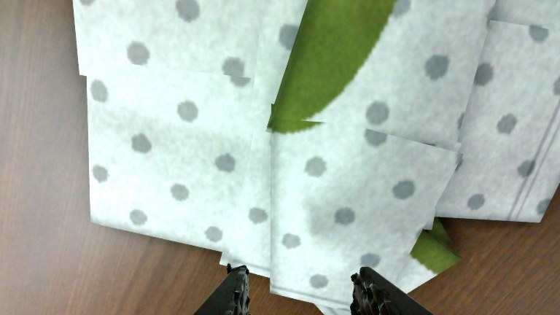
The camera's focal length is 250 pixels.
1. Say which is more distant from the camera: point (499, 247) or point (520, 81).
point (499, 247)
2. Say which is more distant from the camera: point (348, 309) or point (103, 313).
point (103, 313)
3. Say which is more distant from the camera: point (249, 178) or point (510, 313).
point (510, 313)
